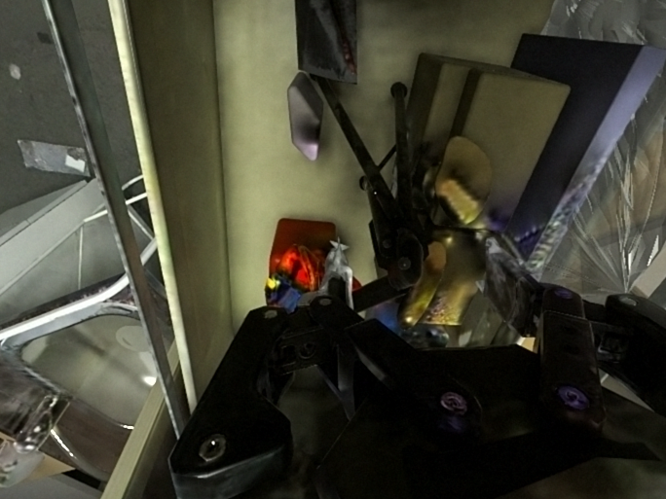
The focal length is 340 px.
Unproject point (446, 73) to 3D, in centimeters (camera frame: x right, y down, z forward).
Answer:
(9.0, -13.8, 25.1)

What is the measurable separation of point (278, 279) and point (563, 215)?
25.7 cm

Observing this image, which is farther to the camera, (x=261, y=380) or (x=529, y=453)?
(x=261, y=380)

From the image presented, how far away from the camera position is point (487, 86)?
0.230 metres

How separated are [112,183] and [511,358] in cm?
16.9

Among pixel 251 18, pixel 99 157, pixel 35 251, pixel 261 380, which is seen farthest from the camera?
pixel 35 251

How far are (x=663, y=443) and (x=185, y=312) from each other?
0.307 meters

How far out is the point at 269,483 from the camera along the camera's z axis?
72 mm

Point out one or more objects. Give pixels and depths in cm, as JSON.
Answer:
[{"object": "small black tripod", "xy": [390, 236], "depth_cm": 19.0}]

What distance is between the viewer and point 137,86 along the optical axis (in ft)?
0.624

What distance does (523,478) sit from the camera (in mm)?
62

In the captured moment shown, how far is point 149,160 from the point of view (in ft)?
0.706

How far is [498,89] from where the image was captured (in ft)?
0.757

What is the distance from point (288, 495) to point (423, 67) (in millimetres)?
327

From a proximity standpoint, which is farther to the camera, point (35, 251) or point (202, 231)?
point (35, 251)

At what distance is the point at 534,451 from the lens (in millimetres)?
67

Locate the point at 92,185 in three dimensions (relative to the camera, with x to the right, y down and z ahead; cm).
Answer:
(-96.4, -27.0, 142.6)

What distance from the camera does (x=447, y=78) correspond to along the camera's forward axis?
0.253 meters
